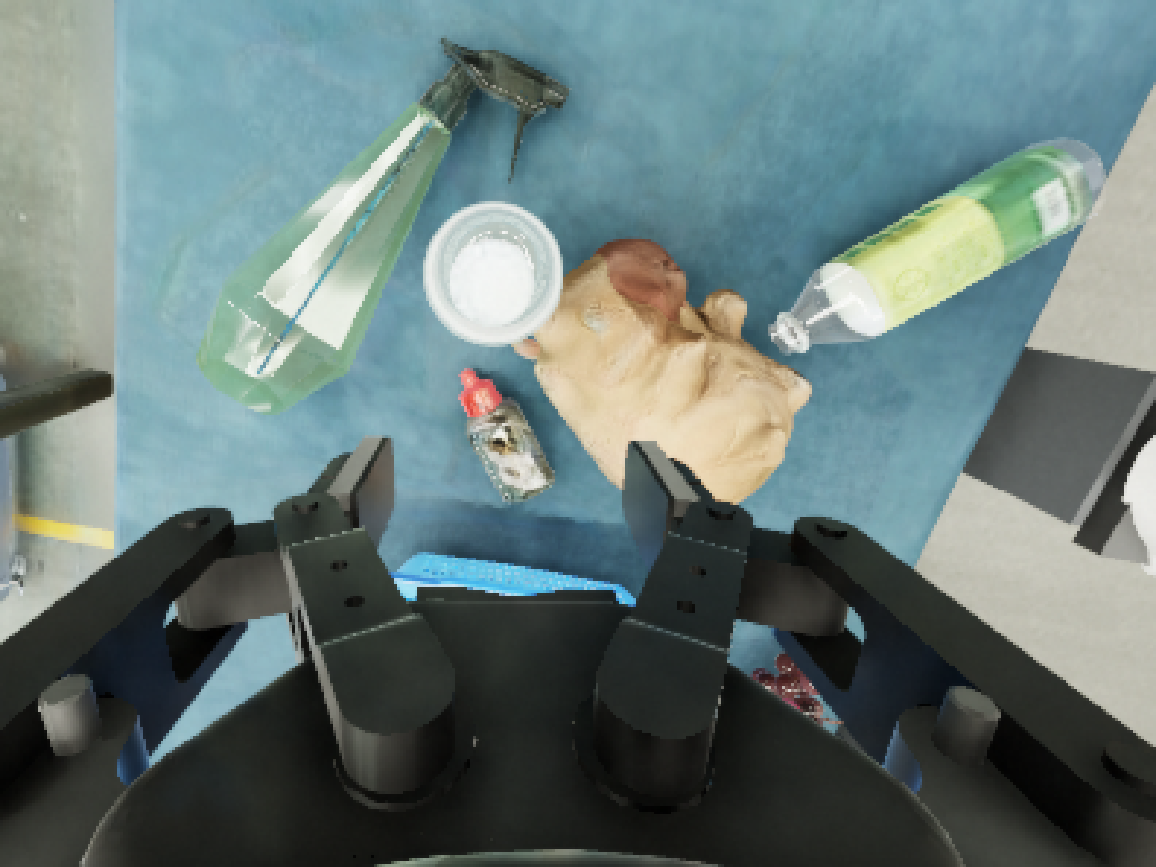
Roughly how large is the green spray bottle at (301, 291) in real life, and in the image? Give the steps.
Real size: about 19.2 cm
Edges: (250, 408), (365, 146)
Apparent size = sqrt((365 - 250)^2 + (408 - 146)^2) = 286 px
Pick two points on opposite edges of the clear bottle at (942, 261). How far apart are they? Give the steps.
Real size: about 6.5 cm
Edges: (913, 210), (959, 291)
Apparent size = sqrt((959 - 913)^2 + (291 - 210)^2) = 93 px
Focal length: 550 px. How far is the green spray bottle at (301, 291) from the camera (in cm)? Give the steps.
Distance = focal length * real size / apparent size = 550 * 19.2 / 286 = 36.9 cm
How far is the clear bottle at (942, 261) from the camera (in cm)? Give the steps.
Distance = focal length * real size / apparent size = 550 * 6.5 / 93 = 38.4 cm
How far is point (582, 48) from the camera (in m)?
0.377
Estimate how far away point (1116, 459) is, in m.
0.468
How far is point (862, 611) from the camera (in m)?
0.085
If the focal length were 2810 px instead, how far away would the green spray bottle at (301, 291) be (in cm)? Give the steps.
Distance = focal length * real size / apparent size = 2810 * 19.2 / 286 = 188.6 cm
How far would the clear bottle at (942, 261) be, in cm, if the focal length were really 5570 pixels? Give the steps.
Distance = focal length * real size / apparent size = 5570 * 6.5 / 93 = 389.3 cm
